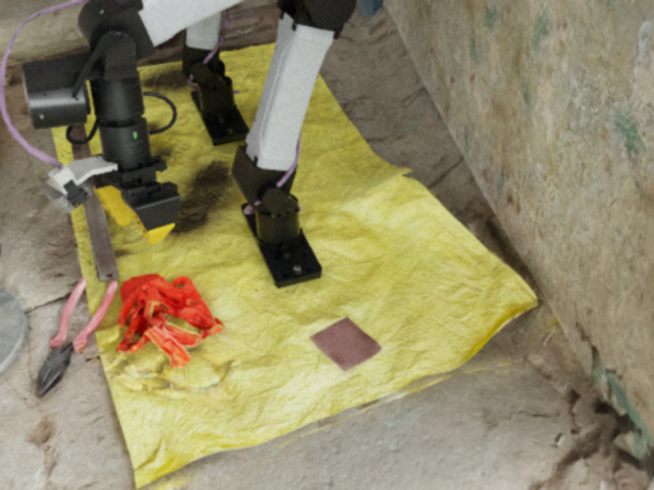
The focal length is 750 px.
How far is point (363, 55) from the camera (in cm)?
159.7
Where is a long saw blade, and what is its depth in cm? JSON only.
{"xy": [102, 252], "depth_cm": 111.9}
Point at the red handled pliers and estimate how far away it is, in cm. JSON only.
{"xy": [61, 355], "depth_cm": 96.3}
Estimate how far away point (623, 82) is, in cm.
71.8
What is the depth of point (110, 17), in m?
0.787
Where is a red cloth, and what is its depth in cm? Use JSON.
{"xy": [175, 340], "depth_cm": 93.2}
